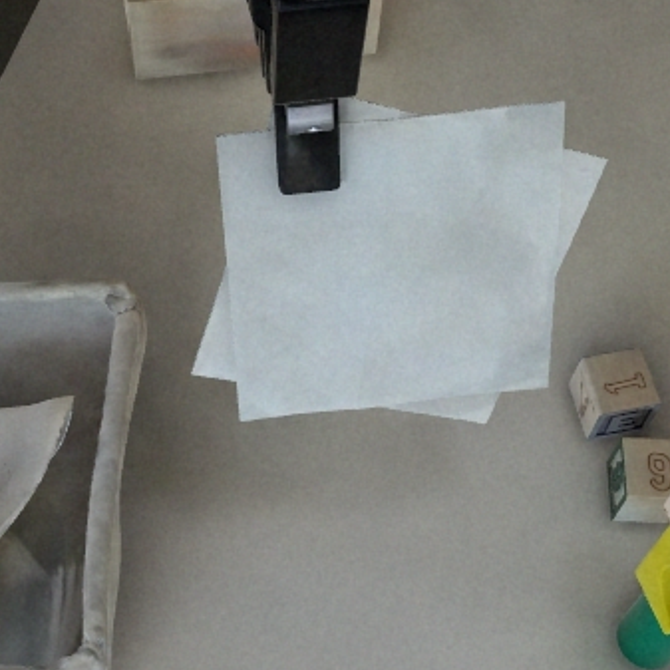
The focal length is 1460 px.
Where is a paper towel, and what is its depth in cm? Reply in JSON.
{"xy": [432, 269], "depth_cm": 53.5}
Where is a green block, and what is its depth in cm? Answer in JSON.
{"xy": [655, 647], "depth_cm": 61.4}
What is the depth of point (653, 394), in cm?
67.0
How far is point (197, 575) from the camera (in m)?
0.657
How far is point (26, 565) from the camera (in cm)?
64.6
